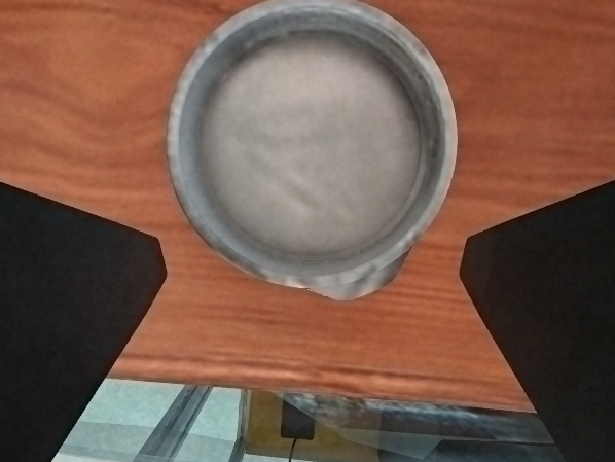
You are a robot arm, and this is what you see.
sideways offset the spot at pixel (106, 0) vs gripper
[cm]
left by 7.7 centimeters
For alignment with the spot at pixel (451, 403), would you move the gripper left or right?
right
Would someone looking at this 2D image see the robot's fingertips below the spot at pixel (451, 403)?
no
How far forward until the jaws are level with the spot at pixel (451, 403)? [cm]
roughly 1.8 centimeters
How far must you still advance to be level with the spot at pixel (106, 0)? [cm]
roughly 8.3 centimeters
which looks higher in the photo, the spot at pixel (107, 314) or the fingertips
the fingertips
